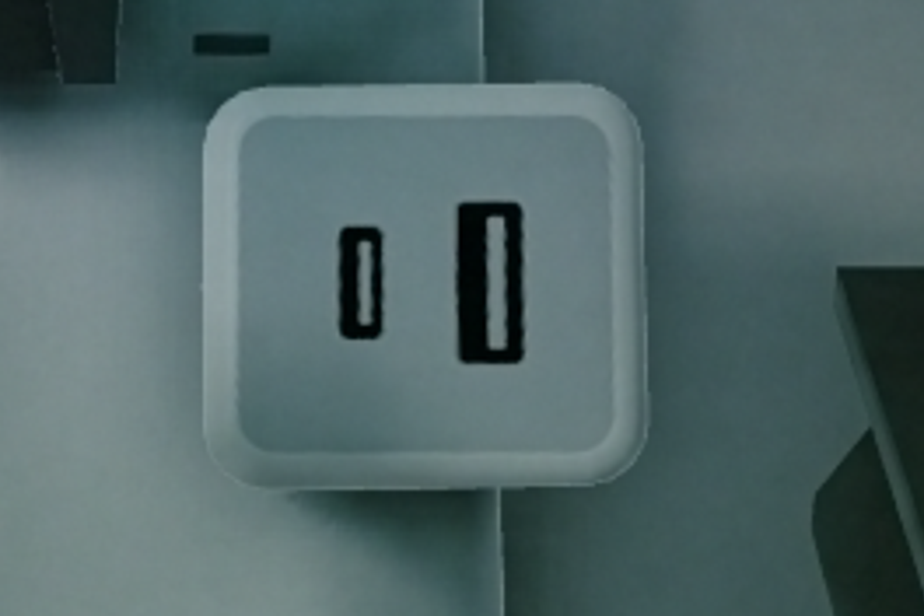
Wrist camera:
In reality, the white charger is 34 millimeters wide.
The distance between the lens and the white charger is 202 millimeters.
